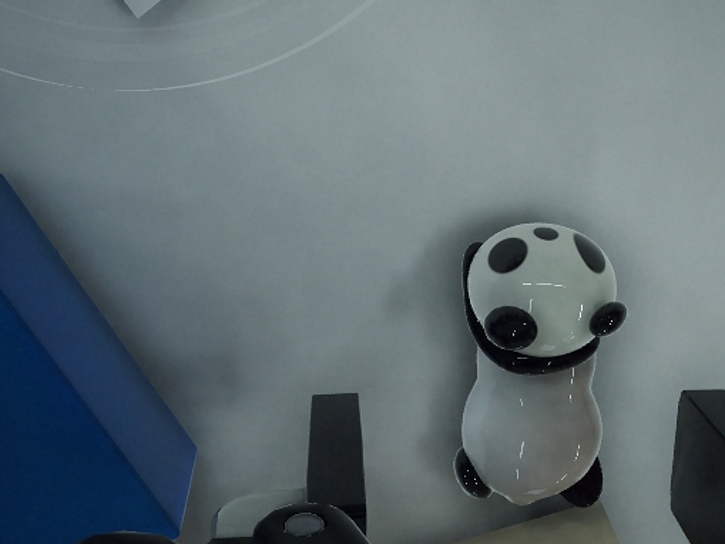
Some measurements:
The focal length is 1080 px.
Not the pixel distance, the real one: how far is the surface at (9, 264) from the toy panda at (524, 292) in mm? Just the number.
79
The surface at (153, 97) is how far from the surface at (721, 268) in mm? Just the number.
102
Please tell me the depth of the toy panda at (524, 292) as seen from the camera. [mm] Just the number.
168
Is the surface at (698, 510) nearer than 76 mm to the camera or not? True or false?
false
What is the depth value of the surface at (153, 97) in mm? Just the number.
177
